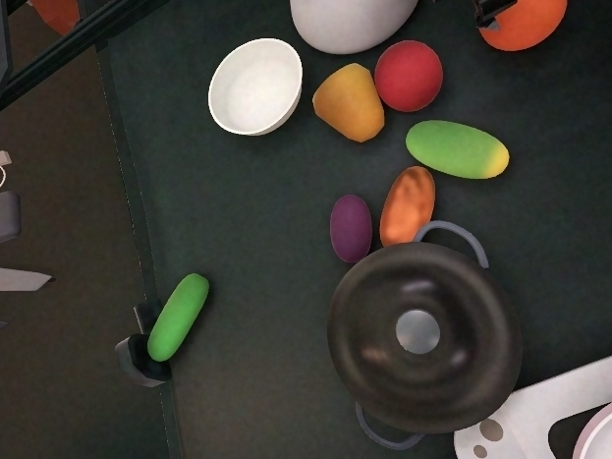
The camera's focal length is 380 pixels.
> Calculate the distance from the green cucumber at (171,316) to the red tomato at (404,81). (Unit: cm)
28.2 cm.
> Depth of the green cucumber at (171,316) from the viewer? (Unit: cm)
34.0 cm.
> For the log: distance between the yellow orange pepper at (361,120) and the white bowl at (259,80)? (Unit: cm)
14.0 cm.
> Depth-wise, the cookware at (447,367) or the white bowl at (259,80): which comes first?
The cookware.
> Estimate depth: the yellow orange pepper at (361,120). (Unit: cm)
31.2 cm.
